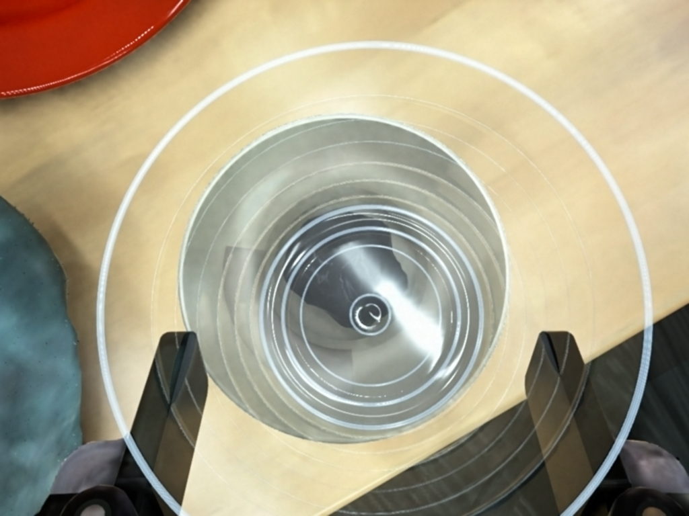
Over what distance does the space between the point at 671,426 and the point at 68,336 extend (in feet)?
4.473

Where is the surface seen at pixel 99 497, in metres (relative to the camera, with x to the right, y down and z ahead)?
(-0.041, 0.040, 0.098)

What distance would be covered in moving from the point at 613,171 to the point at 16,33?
0.961 feet

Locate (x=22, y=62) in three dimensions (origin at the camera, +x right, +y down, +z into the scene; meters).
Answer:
(-0.147, -0.090, 0.269)

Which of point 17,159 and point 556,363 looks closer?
point 556,363

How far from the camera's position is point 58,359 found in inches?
9.57

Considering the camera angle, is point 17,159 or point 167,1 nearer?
point 167,1

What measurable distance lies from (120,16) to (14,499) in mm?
216

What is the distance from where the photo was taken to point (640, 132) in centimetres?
29.0

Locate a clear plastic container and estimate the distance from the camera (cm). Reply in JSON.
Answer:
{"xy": [477, 316], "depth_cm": 16.4}

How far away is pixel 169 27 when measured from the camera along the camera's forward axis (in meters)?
0.290

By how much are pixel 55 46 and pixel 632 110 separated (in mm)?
277

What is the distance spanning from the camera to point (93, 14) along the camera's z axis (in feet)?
0.891

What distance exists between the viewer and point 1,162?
0.951 ft

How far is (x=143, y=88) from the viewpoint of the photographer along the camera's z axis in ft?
0.951

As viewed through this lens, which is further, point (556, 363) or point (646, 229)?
point (646, 229)

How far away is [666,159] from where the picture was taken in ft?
0.951

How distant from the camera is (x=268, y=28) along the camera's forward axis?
0.290m
